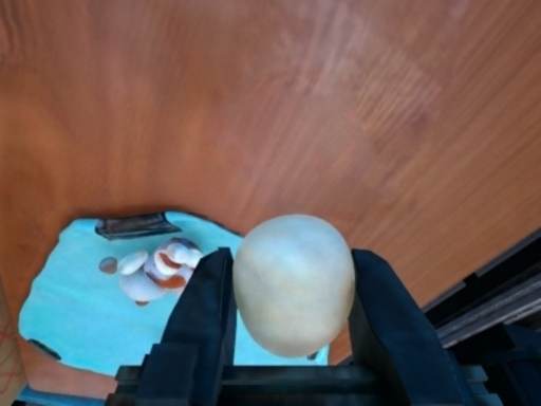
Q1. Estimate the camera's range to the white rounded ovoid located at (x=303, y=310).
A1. About 8.3 centimetres

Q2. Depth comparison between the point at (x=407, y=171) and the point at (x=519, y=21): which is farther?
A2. The point at (x=407, y=171)

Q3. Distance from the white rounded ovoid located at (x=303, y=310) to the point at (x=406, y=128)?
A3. About 11.0 centimetres

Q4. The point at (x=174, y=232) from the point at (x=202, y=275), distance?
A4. About 10.5 centimetres

